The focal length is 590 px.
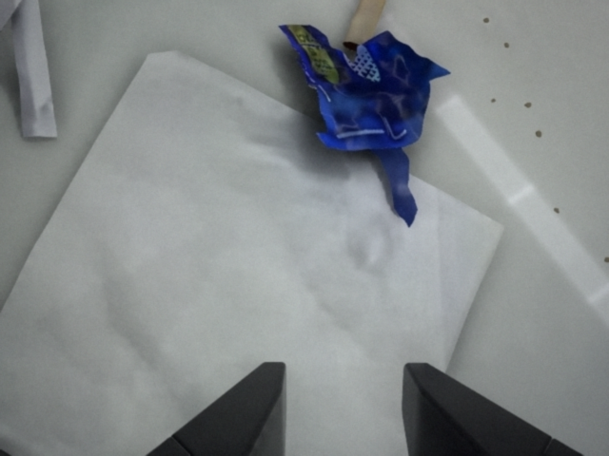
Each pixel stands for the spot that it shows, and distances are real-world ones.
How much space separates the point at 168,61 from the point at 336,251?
0.081 meters

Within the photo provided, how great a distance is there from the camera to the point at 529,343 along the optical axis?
0.172 meters

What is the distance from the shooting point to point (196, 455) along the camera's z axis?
0.068 metres

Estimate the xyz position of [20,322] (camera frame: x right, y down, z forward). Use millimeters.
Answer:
(-81, 27, 169)

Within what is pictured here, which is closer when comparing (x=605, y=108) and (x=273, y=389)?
(x=273, y=389)

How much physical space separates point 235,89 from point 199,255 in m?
0.055

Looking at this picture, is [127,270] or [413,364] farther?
[127,270]

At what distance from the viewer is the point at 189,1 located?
0.204 m

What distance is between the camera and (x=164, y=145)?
18.4 cm

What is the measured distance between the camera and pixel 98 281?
0.170 metres

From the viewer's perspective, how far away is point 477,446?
7.1 cm

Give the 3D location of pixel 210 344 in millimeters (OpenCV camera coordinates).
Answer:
(-26, 32, 164)

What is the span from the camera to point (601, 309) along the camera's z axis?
175 mm

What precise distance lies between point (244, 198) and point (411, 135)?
0.178 feet

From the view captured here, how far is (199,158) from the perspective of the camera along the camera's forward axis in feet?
0.601

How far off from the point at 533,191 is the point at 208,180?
101mm
